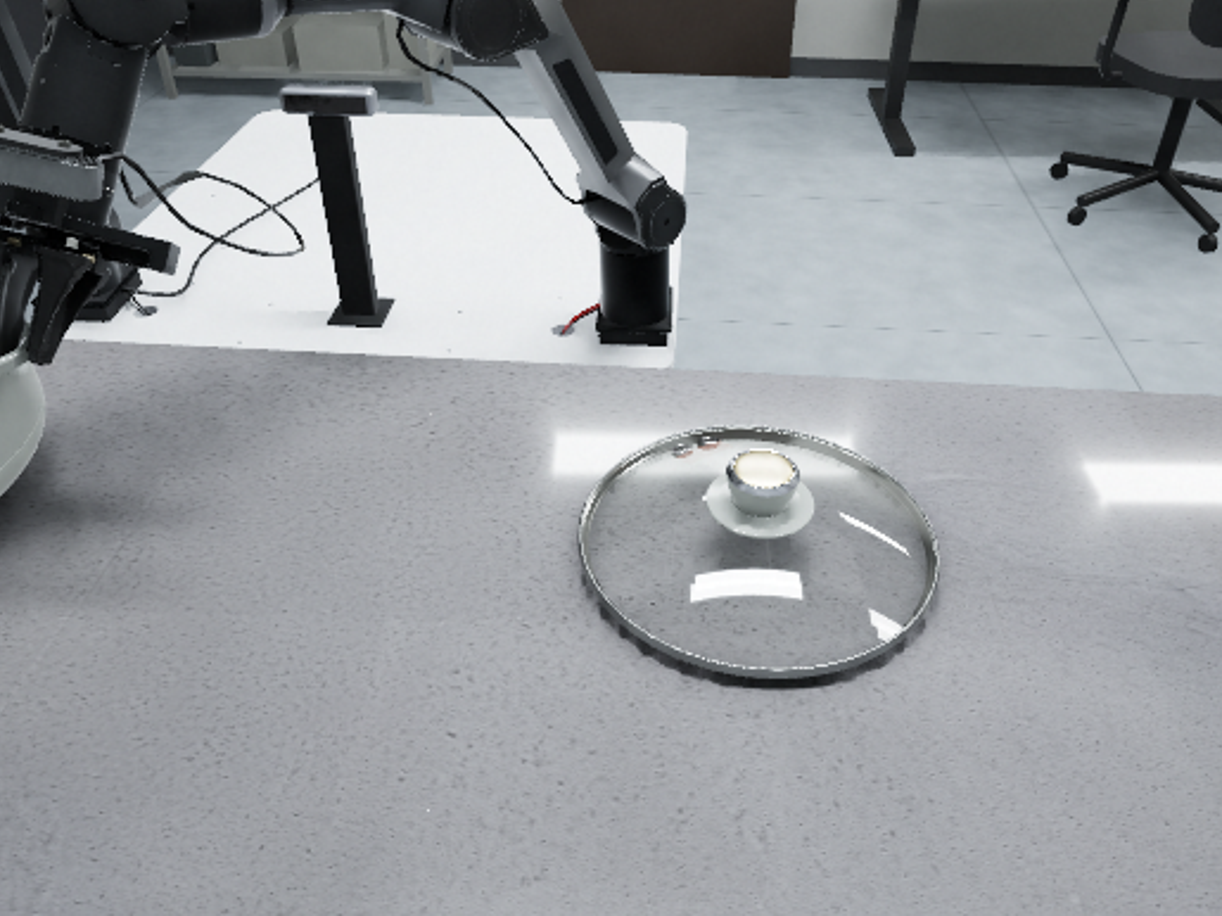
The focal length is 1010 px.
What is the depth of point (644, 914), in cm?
46.7
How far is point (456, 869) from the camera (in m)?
0.48
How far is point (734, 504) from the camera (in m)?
0.64
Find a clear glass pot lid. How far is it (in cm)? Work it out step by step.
Location: (727, 549)
Opposite edges: (579, 551), (939, 551)
Span in pixels = 939 - 579 = 360 px
Actual span ~ 23.0 cm
Distance = focal length * actual span / span in pixels = 1010 * 23.0 / 360 = 64.5 cm
